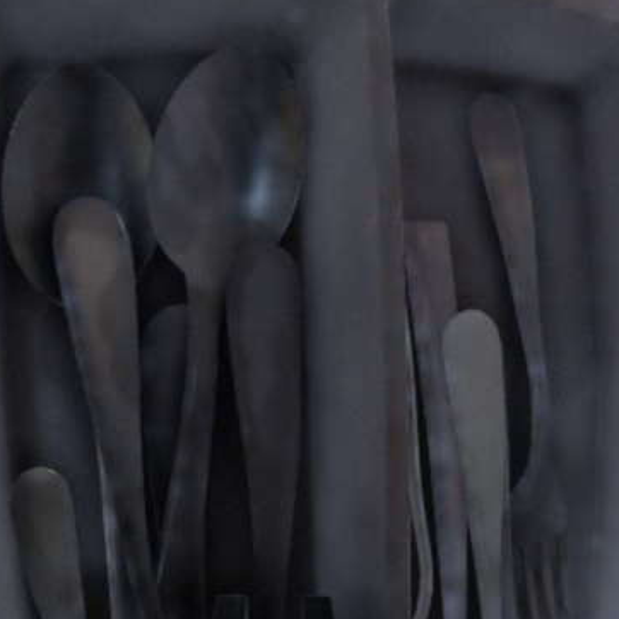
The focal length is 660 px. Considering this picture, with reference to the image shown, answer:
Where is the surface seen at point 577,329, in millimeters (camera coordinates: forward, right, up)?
(192, 81, -4)

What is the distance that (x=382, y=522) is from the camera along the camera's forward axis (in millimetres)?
131

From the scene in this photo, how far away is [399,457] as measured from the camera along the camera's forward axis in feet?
0.428

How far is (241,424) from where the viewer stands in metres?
0.151

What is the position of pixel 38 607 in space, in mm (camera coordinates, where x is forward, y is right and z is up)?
(141, -67, -71)

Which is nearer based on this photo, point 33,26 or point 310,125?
point 33,26

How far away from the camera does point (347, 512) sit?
14.6 cm

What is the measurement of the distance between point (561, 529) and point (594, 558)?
0.018 meters

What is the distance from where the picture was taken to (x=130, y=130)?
0.499ft

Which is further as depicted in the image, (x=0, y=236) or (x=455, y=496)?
(x=455, y=496)

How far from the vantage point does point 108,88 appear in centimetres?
14.7

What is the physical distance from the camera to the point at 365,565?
138 millimetres

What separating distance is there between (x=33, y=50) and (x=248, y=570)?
14.5 cm

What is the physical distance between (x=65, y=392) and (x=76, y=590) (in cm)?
5.0

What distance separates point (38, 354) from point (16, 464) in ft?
0.090

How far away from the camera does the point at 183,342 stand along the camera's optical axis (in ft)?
0.516
